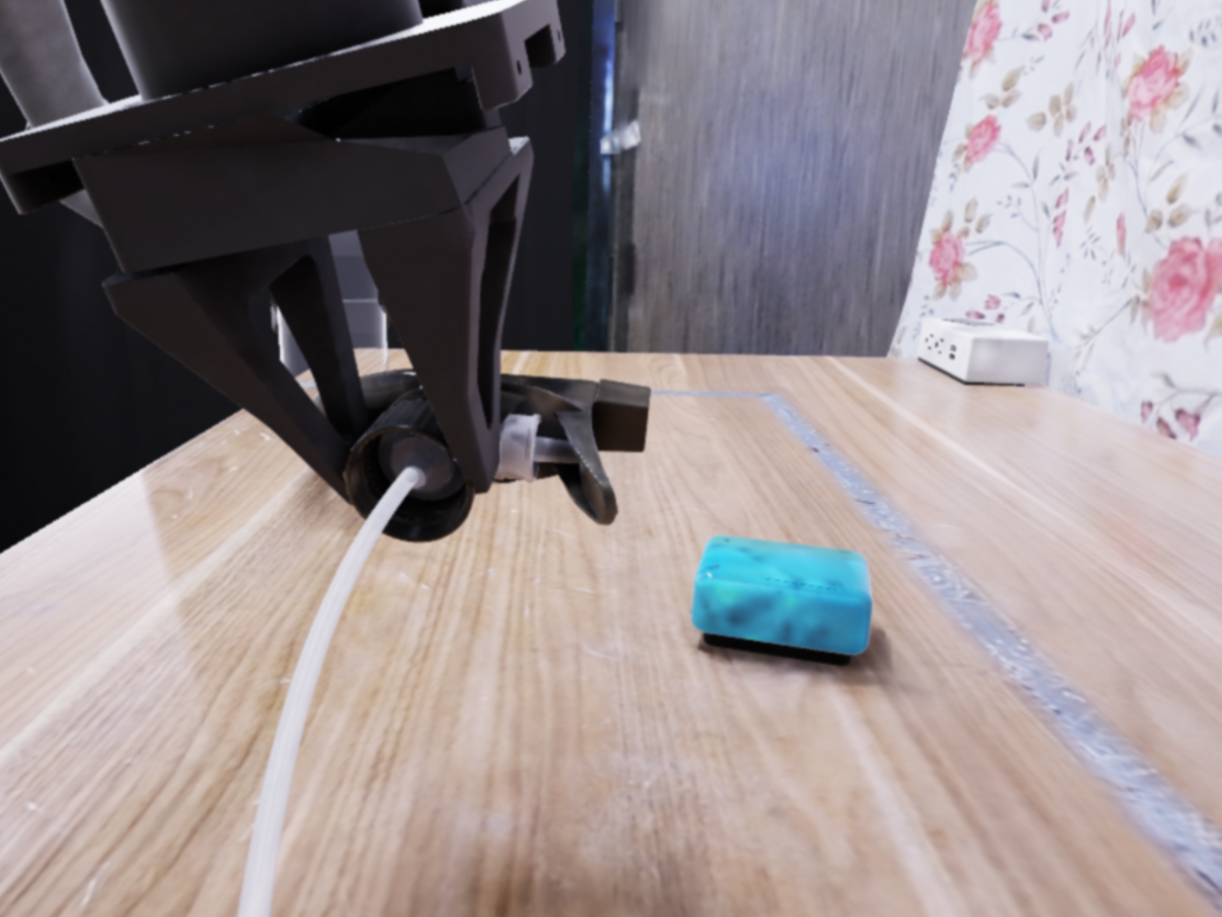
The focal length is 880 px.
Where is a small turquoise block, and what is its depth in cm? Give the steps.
Position in the image: (745, 585)
Endpoints: (693, 589), (871, 611)
Span in pixels = sqrt((871 - 693)**2 + (611 - 589)**2) = 179 px
Real span ~ 6.6 cm
Distance = focal length * real span / span in pixels = 880 * 6.6 / 179 = 32.4 cm
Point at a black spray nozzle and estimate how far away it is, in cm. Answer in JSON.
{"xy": [426, 475], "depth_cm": 21.5}
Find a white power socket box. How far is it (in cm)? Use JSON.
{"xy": [983, 340], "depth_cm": 83.5}
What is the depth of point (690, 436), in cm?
67.1
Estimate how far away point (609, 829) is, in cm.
25.4
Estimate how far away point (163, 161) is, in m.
0.156
